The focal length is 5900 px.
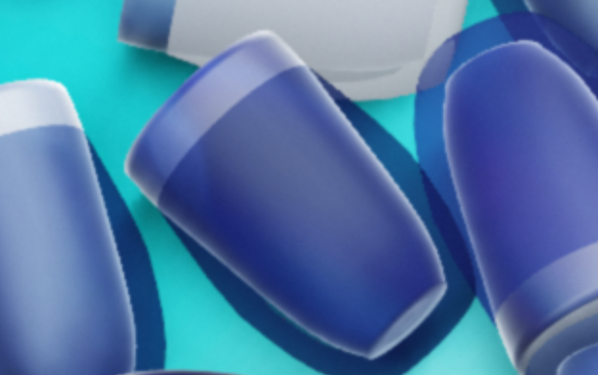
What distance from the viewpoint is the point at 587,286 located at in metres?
1.020

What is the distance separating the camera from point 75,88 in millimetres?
1071

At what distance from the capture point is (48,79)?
3.517ft

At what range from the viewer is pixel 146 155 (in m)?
1.037

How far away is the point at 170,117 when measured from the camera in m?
1.033

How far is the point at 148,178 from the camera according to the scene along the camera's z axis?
1.040m

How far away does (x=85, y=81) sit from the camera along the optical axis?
3.517ft

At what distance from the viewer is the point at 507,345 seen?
1034 mm
